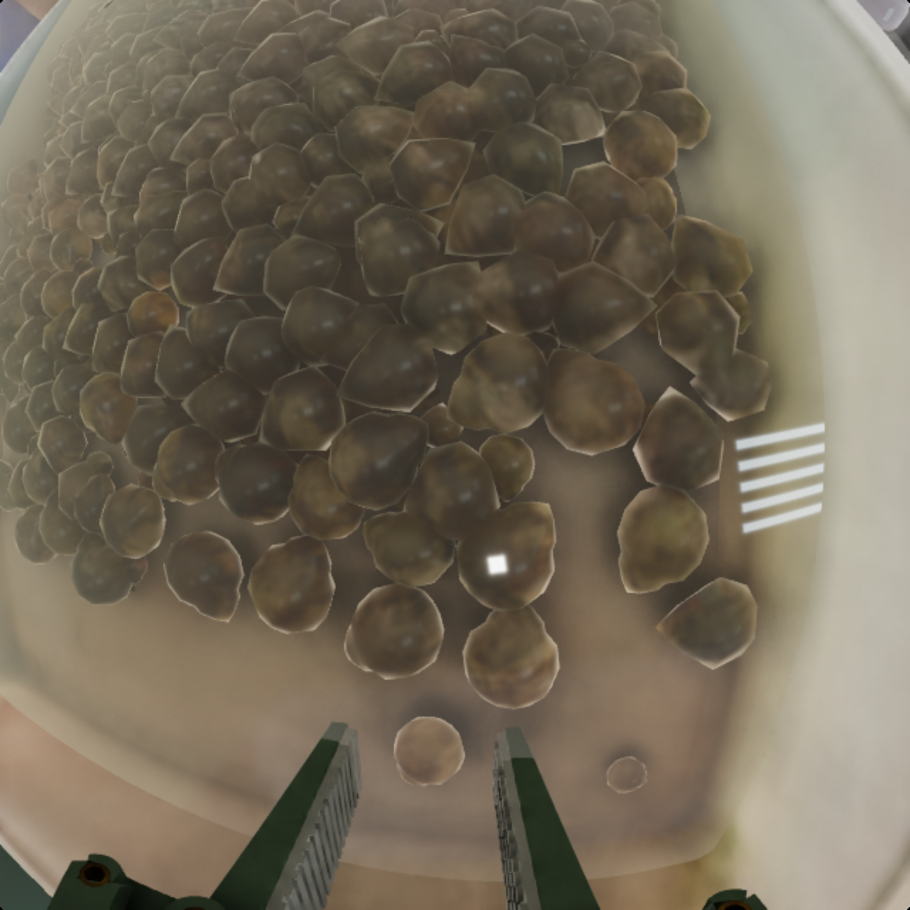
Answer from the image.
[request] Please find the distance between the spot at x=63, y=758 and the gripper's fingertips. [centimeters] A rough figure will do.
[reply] Distance is 18cm.
